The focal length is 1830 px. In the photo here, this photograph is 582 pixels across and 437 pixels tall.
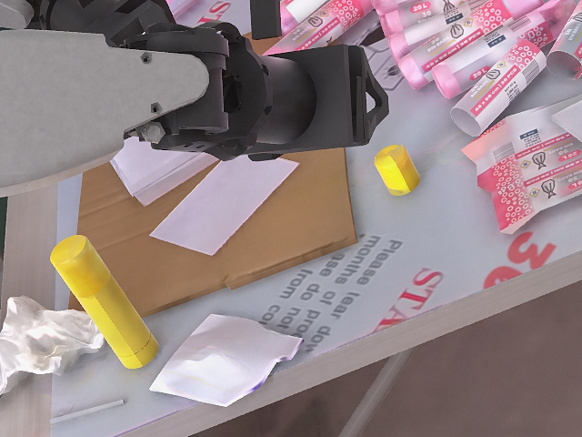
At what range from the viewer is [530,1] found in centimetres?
141.2

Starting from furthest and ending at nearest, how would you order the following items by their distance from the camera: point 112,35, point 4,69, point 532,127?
point 112,35, point 532,127, point 4,69

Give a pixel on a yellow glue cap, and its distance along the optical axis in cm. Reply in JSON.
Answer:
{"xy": [396, 177], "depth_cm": 134.9}

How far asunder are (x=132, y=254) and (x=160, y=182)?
3.25 inches

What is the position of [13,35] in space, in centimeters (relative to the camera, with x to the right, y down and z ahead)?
(-16.2, -10.6, 106.3)

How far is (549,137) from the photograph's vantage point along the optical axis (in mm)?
1314

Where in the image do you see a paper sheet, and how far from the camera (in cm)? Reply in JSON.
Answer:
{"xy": [205, 160], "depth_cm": 149.5}

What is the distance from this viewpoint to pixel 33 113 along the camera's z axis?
1.061 meters

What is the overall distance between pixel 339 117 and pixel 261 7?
9.2 cm

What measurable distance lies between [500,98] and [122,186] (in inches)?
13.52

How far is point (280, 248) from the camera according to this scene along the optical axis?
4.483 ft

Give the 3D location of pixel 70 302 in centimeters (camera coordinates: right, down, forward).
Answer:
(-17.3, 6.6, 143.1)

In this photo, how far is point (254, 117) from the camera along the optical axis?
1158 mm

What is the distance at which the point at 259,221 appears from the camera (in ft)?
4.602

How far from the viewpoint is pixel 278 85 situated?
1172 millimetres

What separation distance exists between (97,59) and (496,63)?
1.352 ft

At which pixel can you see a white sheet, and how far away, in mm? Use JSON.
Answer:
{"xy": [194, 224], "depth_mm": 1434}

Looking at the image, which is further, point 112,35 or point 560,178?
point 112,35

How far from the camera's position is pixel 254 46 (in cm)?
159.9

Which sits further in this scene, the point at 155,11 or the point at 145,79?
the point at 155,11

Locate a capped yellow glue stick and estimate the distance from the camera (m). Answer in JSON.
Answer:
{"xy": [113, 317], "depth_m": 1.310}
